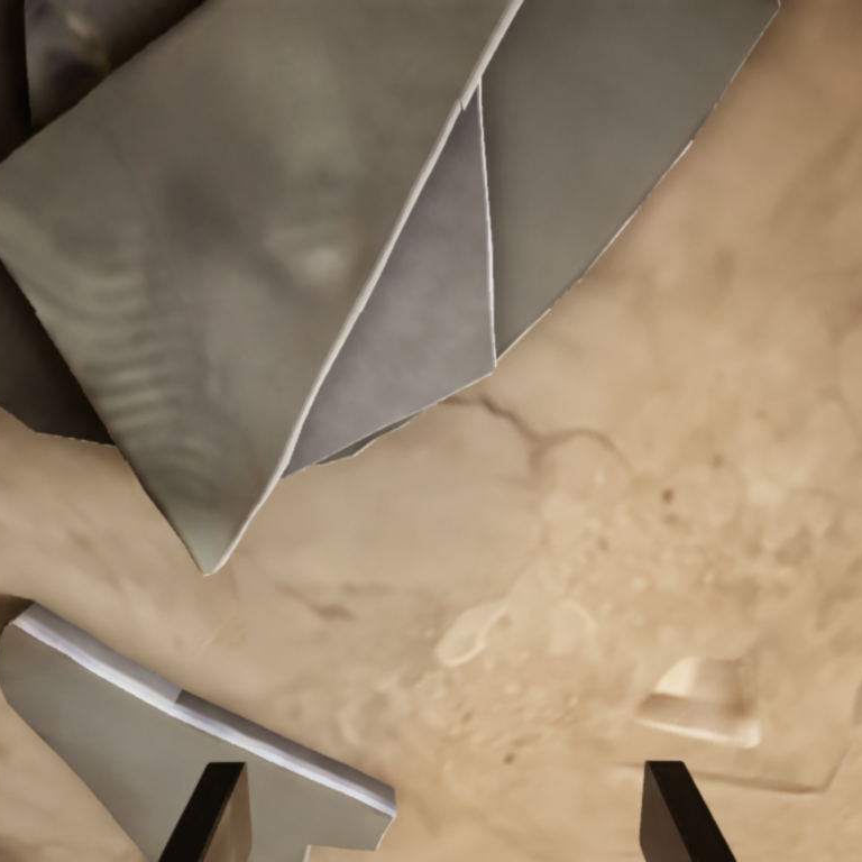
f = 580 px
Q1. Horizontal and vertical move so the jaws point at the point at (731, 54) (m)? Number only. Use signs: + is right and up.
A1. (0.092, 0.184)

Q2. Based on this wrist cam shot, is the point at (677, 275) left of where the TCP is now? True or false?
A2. False.

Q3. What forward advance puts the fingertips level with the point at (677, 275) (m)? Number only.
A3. 0.113

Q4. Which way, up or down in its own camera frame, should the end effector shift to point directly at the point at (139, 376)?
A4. up

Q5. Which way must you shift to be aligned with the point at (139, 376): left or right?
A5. left

